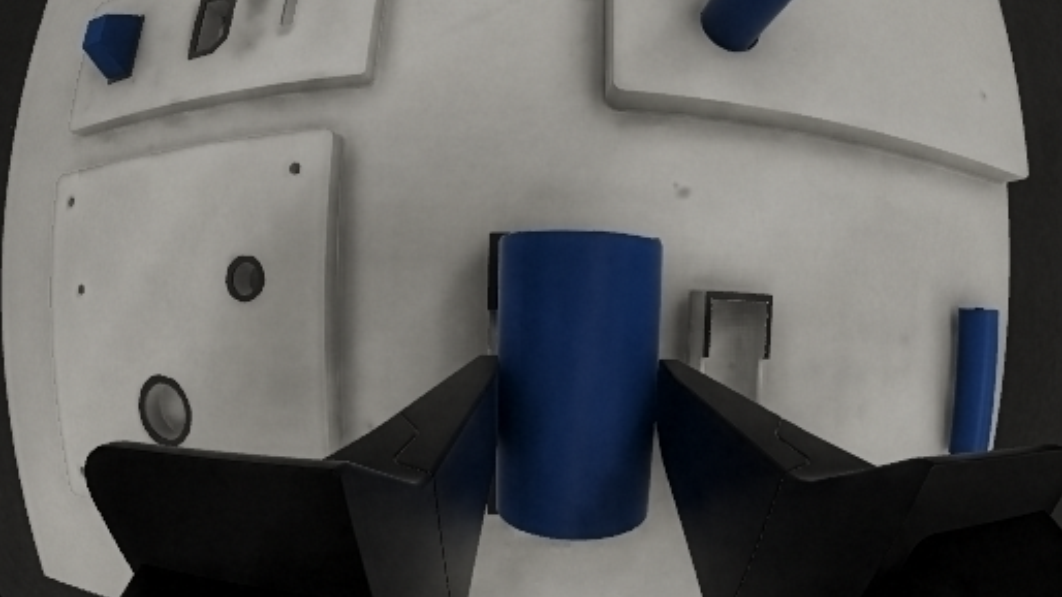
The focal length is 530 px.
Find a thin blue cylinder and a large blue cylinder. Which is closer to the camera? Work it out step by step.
Thin blue cylinder: pixel (974, 412), depth ~ 13.6 cm
Large blue cylinder: pixel (583, 430), depth ~ 9.5 cm
Comparison: 9.5 < 13.6
Answer: large blue cylinder
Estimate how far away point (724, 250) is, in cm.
13.9
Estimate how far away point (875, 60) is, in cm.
12.0
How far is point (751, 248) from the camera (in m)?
0.139
